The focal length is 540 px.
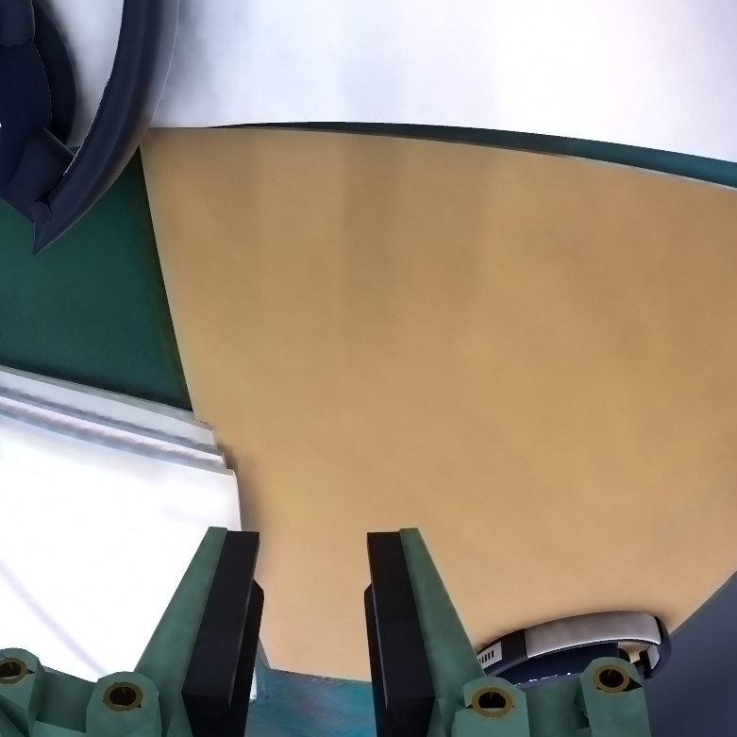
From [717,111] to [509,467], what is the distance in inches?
6.67

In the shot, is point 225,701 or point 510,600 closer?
point 225,701

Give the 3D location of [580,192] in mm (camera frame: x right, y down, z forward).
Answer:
(68, -54, 154)

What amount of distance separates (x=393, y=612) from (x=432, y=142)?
12.5cm

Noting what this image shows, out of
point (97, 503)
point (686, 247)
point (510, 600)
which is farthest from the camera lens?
point (510, 600)

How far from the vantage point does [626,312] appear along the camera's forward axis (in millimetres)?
181

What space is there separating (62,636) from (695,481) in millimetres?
540

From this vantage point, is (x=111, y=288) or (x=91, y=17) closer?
(x=91, y=17)

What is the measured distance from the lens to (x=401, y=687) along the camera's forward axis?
76 mm

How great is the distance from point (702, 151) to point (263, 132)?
14.1 cm

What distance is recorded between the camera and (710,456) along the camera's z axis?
0.759 ft

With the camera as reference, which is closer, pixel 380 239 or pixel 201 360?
pixel 380 239

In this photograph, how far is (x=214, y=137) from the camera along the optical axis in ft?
0.487

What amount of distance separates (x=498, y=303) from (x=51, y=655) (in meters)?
0.626

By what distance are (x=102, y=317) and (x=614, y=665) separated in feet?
0.704

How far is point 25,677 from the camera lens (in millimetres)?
61

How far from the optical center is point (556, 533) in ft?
0.894

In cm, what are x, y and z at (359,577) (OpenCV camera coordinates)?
(-0.4, 12.9, 31.2)

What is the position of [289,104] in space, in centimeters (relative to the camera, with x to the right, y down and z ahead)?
(-2.3, -7.7, 14.2)

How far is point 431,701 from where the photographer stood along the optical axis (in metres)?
0.075

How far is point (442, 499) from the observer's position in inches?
10.03

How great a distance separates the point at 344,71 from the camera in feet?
0.443

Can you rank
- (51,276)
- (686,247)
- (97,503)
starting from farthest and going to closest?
(97,503) > (51,276) > (686,247)
